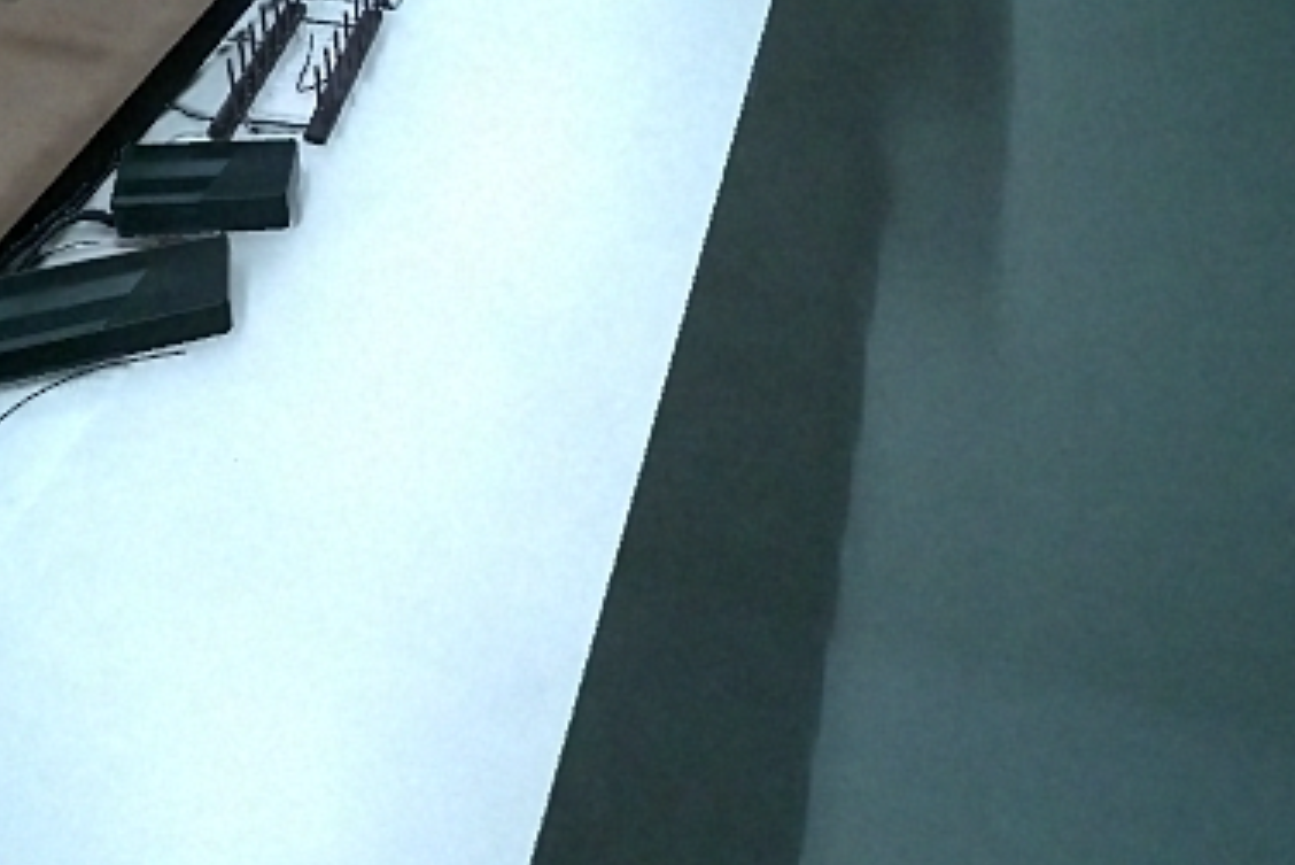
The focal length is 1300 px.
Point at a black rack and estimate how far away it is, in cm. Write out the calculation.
Position in the image: (328, 115)
Edges: (248, 31), (354, 80)
Span in the image = sqrt((354 - 248)**2 + (80 - 31)**2) = 117 px
Physical span ~ 15.1 cm
Depth = focal length * physical span / span in the image = 1300 * 15.1 / 117 = 167.8 cm
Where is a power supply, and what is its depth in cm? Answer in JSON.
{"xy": [180, 280], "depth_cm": 139.5}
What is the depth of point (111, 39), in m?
1.789
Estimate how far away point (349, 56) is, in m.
1.717
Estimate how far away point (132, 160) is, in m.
1.531
